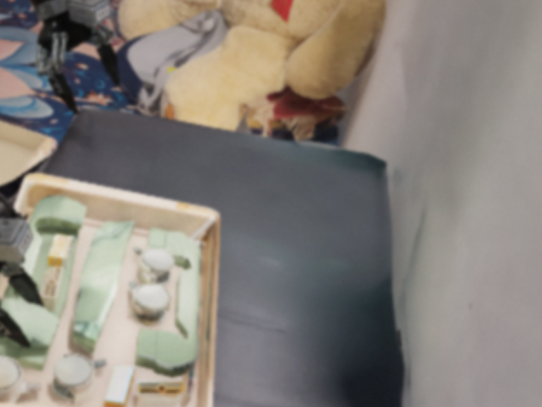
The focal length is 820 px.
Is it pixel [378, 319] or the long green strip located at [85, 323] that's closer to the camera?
The long green strip located at [85, 323]
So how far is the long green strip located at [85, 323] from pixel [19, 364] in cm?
Approx. 9.1cm
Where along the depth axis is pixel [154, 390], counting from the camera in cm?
Approx. 94.2cm
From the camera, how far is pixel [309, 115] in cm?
Approx. 210.0cm
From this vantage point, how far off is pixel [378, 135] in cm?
Approx. 168.8cm
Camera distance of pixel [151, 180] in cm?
Approx. 129.4cm
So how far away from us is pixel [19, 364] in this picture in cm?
Approx. 94.9cm
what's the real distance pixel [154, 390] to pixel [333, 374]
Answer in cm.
Approx. 24.1cm
